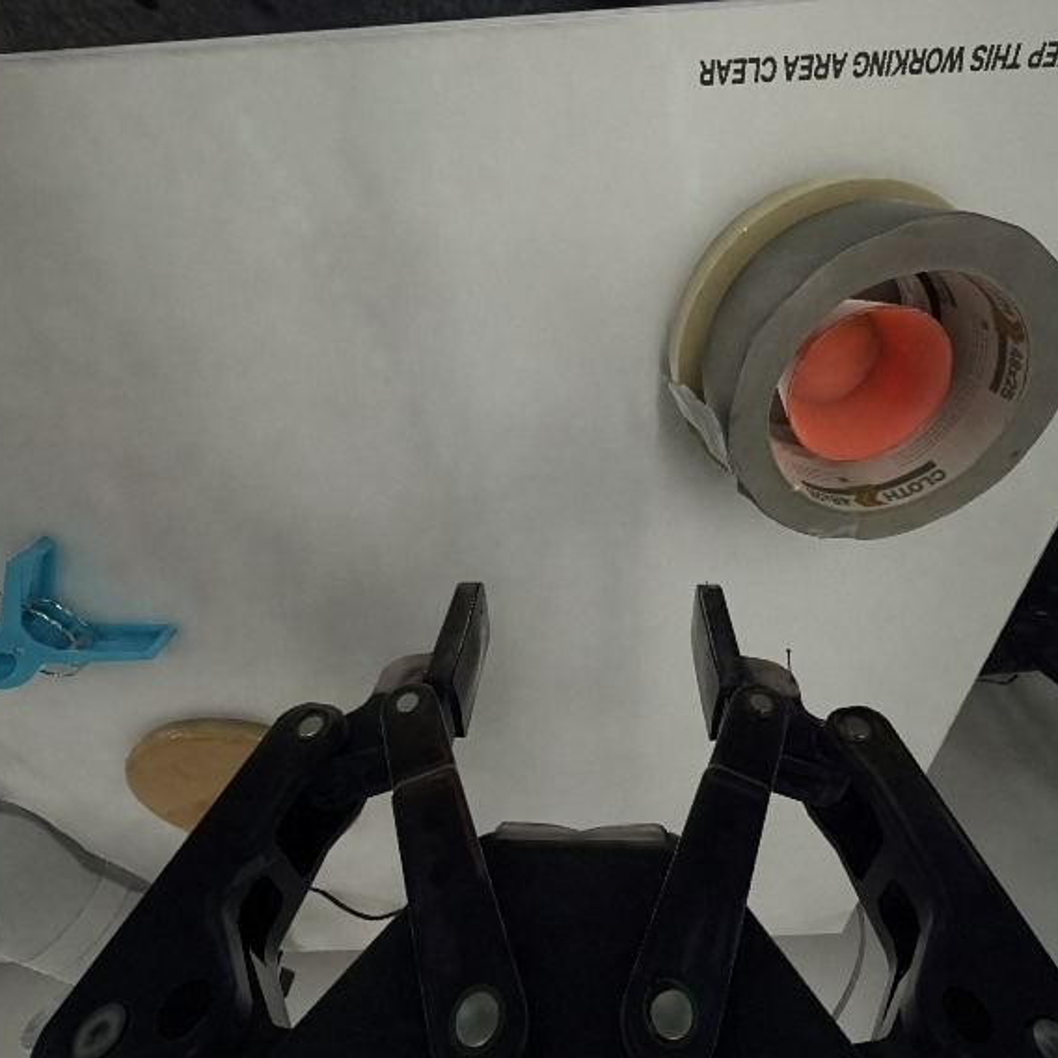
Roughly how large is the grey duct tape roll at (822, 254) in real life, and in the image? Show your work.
Real size ≈ 11.0 cm
Opposite edges: (765, 243), (1002, 479)
Size in the image = sqrt((1002 - 765)^2 + (479 - 243)^2) = 334 px
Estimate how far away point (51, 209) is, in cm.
19.6
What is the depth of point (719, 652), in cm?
12.9
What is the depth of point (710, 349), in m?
0.19
